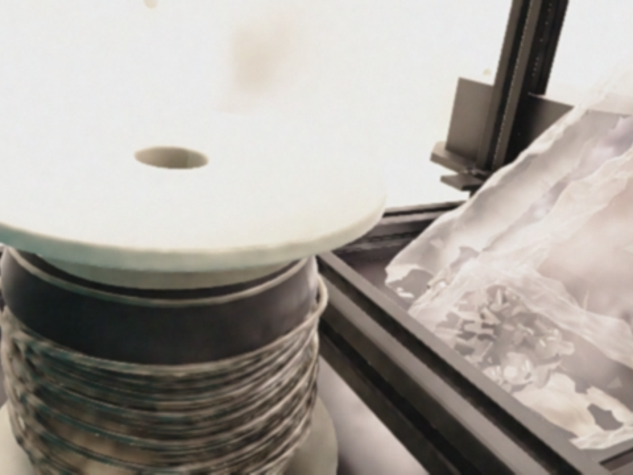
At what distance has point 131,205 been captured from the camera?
106 mm

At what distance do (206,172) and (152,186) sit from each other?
16 millimetres

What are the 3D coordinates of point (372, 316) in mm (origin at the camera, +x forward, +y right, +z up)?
(178, 17, -24)

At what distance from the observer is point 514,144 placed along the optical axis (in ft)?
1.048

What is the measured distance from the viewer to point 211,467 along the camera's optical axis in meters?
0.129

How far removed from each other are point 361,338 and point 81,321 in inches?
2.92

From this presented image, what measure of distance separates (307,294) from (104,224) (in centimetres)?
5.6

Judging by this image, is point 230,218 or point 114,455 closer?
point 230,218

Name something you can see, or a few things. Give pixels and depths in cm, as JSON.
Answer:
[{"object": "white wire spool", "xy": [223, 242], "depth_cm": 9.6}]

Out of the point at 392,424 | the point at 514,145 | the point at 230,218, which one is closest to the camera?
the point at 230,218

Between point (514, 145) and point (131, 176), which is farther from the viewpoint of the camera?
point (514, 145)

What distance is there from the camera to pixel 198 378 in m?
0.120

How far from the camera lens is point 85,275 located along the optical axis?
113mm

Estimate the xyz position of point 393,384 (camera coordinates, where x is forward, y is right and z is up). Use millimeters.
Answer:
(149, 19, -37)

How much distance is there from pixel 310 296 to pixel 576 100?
0.233 meters

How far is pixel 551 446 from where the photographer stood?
0.126m

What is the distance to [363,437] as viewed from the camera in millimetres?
182

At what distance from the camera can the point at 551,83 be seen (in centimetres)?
37.2
